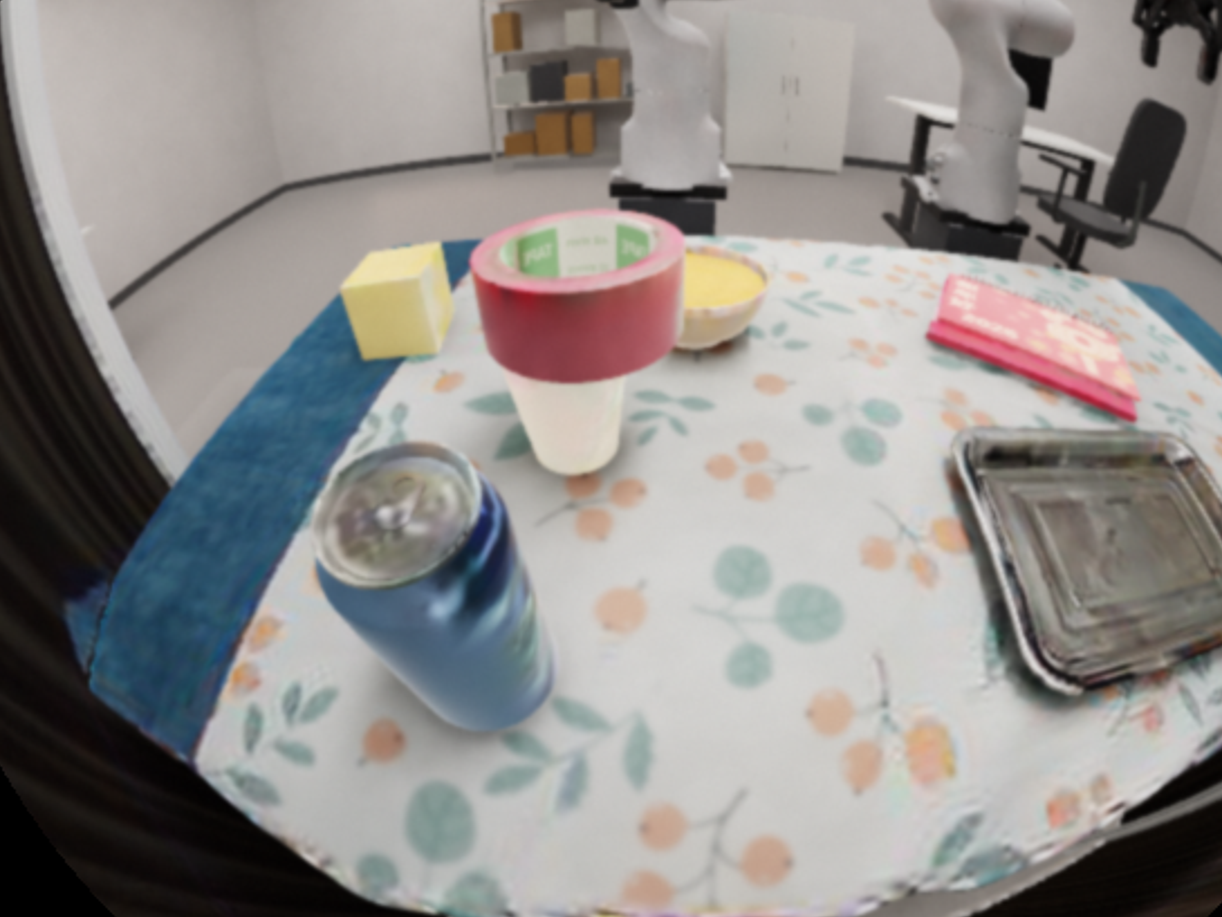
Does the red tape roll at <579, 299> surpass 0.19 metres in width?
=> no
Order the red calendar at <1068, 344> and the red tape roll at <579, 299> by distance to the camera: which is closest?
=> the red tape roll
